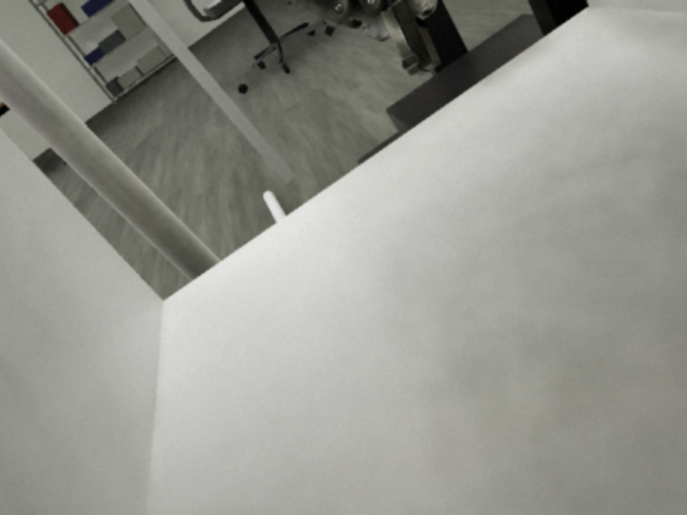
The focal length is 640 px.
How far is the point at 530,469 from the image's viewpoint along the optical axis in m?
0.150

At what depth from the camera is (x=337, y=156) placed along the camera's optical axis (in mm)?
2037

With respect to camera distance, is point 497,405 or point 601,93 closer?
point 497,405

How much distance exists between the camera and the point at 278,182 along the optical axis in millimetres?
2164

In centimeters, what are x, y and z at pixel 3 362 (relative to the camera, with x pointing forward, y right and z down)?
(19.9, -10.7, 3.3)

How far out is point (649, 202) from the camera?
0.651 ft

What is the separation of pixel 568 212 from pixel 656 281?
0.050m

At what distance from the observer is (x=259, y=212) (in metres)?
2.041

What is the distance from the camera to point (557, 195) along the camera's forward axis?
0.228 metres

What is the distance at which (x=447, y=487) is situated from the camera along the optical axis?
15.9 cm

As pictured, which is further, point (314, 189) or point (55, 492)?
point (314, 189)

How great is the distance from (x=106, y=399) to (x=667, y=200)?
0.207 metres

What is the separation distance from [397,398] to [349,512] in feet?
0.124

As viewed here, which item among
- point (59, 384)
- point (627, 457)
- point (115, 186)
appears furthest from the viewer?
point (115, 186)

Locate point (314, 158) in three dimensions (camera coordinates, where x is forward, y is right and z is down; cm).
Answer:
(215.0, -9.9, -33.6)

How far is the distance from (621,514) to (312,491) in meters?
0.086

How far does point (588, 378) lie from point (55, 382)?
0.560 feet

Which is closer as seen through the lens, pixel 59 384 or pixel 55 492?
pixel 55 492

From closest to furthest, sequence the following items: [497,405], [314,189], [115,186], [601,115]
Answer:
[497,405], [601,115], [115,186], [314,189]

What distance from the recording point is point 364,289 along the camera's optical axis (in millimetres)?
252

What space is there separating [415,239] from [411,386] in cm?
8.1

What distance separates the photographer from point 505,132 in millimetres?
288

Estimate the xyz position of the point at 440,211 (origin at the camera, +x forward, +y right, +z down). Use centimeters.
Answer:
(26.7, 4.0, -1.9)
